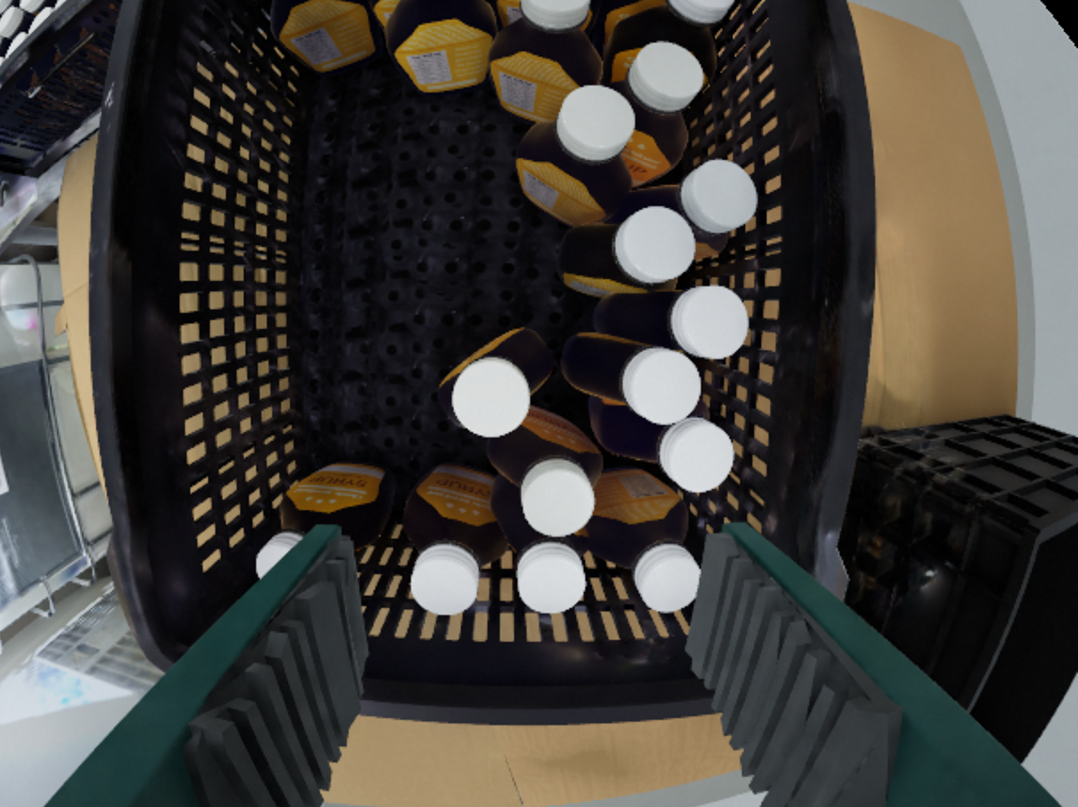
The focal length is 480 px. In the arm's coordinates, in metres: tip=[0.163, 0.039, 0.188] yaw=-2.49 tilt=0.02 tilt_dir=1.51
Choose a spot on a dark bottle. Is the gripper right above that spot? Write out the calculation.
Dark bottle: at (463, 29)
Where the gripper would land: (521, 412)
Offset right in the picture: about -0.036 m
Offset up in the picture: about 0.246 m
Picture right, in the arm's axes = (cos(yaw), sin(yaw)) = (cos(-2.49), sin(-2.49)) = (-0.795, -0.606)
Picture up, in the arm's axes = (-sin(yaw), cos(yaw)) = (0.606, -0.795)
Move = offset right * picture right + offset up * picture up = -0.036 * (-0.795, -0.606) + 0.246 * (0.606, -0.795) = (0.178, -0.174) m
New position = tip + move = (0.163, 0.039) + (0.178, -0.174) = (0.341, -0.135) m
Distance to move = sqrt(0.178^2 + (-0.174)^2) = 0.249 m
Lined up (within 0.02 m)? 0.249 >= 0.02, so no
